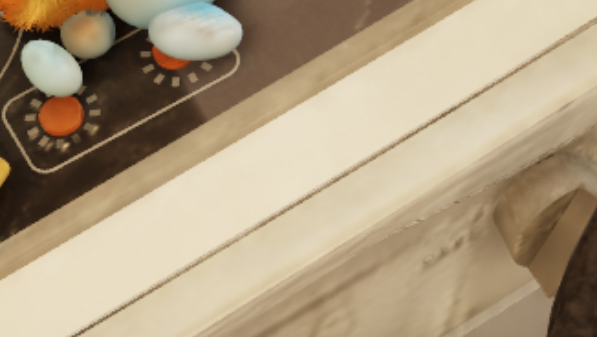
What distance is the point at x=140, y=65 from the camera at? Roughly 19.1 in from the viewpoint.
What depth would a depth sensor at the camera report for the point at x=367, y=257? 19.1 in or so.
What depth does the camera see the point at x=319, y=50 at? It's 18.8 in away.
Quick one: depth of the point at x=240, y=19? Around 19.2 in.
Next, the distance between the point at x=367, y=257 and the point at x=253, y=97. Just about 2.3 in.
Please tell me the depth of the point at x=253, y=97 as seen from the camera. About 18.6 in.
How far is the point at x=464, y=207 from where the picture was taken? Estimated at 19.5 in.
